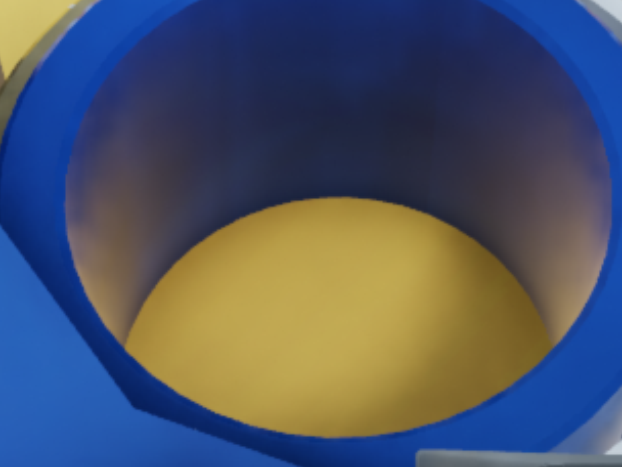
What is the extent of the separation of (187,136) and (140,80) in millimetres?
19

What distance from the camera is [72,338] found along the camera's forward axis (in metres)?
0.166

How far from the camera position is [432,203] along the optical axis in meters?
0.243

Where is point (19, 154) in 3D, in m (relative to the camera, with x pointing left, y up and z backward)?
(0.031, 0.008, -0.189)

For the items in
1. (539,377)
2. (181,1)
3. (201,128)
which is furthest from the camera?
(201,128)

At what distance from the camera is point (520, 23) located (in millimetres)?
198

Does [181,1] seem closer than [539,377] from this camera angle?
No

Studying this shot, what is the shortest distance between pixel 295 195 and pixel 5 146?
0.064 meters

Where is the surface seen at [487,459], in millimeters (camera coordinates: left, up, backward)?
(-8, -10, -78)

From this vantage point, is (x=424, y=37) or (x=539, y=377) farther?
(x=424, y=37)

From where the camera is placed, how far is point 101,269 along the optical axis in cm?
21.4

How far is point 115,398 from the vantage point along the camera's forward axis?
0.163 m

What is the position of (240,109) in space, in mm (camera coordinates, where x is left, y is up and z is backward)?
(9, 16, -223)

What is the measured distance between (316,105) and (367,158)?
1.4 cm

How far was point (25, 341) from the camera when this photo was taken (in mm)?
166

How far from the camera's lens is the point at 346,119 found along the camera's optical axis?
0.230m

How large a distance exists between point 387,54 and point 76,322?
0.192ft

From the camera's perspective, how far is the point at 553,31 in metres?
0.196

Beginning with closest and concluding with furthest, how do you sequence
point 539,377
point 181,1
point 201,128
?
point 539,377 < point 181,1 < point 201,128

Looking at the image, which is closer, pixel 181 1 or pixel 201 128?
pixel 181 1

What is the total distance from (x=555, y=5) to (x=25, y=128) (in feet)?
0.199

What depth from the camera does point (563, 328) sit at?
0.741 feet

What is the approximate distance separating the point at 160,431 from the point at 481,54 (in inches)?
2.74
